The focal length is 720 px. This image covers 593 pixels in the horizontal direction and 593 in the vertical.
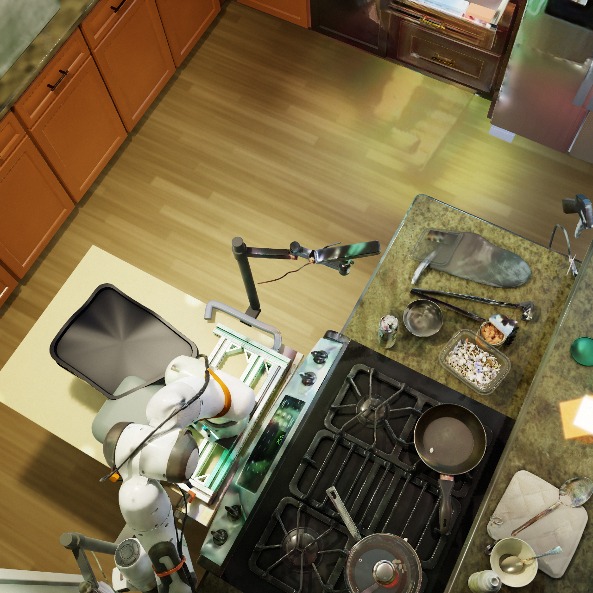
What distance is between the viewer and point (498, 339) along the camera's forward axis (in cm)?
216.2

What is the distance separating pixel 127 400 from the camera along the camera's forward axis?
80.81 inches

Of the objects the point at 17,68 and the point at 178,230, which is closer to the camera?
the point at 17,68

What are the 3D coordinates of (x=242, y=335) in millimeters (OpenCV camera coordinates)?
(-177, 127, 2326)

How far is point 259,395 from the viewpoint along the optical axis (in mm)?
2246

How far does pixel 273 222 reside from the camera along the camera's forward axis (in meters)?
3.451

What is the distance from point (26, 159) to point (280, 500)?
5.899 ft

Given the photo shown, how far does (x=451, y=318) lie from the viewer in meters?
2.245

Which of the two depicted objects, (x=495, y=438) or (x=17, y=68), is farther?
(x=17, y=68)

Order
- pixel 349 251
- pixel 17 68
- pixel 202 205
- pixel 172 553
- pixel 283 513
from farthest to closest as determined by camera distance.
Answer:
pixel 202 205
pixel 17 68
pixel 283 513
pixel 349 251
pixel 172 553

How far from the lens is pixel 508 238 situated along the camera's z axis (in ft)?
7.683

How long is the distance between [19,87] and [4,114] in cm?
11.9

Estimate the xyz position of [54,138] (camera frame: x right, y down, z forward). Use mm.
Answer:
(-1027, -673, 3040)

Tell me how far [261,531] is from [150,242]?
1.799 meters

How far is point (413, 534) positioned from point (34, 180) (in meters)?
2.123

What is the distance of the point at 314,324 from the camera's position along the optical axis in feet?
10.620

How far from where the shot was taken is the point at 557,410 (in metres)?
1.946
